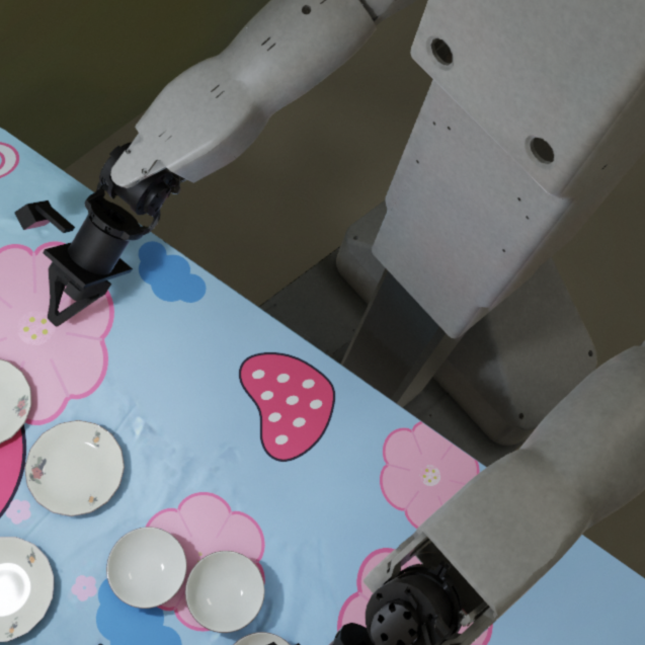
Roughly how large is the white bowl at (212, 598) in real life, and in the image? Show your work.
True span ≈ 8.9 cm
Opposite edges: (224, 551), (224, 632)
Span in pixels = 632 - 551 = 81 px
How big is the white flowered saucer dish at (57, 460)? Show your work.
True span ≈ 11.4 cm
Opposite edges: (31, 494), (117, 442)
Span in pixels = √((117 - 31)² + (494 - 442)²) = 100 px
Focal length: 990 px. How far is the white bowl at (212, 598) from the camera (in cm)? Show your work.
Distance = focal length × true span / span in pixels = 990 × 8.9 / 81 = 108.8 cm
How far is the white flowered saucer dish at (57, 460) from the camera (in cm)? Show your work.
Distance = focal length × true span / span in pixels = 990 × 11.4 / 100 = 112.9 cm
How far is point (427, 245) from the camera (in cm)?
117.3
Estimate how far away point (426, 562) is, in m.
0.842
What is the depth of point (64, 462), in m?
1.193
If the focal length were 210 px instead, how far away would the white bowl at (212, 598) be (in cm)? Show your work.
Distance = focal length × true span / span in pixels = 210 × 8.9 / 81 = 23.1 cm
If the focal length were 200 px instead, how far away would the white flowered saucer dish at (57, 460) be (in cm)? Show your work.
Distance = focal length × true span / span in pixels = 200 × 11.4 / 100 = 22.8 cm
